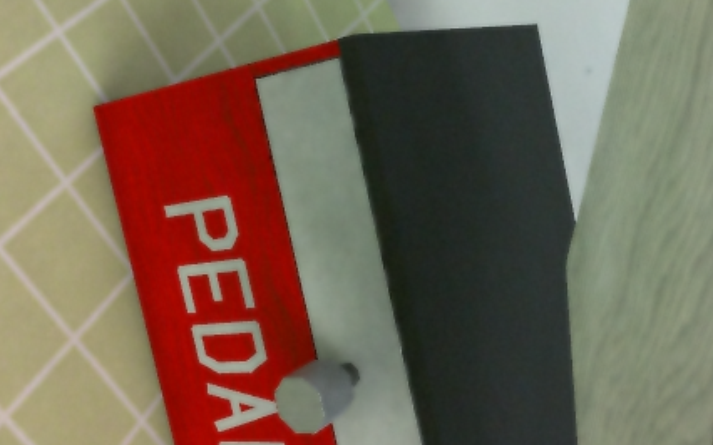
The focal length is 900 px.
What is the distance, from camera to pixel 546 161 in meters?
0.42

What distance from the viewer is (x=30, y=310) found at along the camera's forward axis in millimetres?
348

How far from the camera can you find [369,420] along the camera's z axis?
1.089ft

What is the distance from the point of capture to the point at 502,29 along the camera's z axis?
394 millimetres

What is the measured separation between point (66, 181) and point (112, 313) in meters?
0.06

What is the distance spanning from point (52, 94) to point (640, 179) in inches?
10.00

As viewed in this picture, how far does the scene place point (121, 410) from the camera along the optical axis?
0.38 m

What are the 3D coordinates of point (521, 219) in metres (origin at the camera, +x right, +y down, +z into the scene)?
(0.071, -0.001, 0.387)

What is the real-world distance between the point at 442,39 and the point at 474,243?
8.1cm

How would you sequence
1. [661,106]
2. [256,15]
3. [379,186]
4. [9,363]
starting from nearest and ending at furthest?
1. [661,106]
2. [379,186]
3. [9,363]
4. [256,15]

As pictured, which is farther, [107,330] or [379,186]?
[107,330]

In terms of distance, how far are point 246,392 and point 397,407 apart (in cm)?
7.1

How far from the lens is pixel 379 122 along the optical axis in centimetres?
30.5

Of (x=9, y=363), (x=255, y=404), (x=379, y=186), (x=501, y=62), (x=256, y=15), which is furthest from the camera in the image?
(x=256, y=15)

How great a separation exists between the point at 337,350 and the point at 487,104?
12.1 cm

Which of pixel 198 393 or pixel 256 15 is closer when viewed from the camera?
pixel 198 393

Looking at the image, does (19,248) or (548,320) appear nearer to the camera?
(19,248)

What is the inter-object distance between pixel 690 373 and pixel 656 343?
2.5cm

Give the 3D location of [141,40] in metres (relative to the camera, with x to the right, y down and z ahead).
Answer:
(-0.095, -0.081, 0.405)

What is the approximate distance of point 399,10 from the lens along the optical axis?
0.57 metres

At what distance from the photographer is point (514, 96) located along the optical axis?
0.40 metres

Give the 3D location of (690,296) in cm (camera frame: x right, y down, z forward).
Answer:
(5.8, 1.3, 15.2)

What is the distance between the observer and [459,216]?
1.125ft
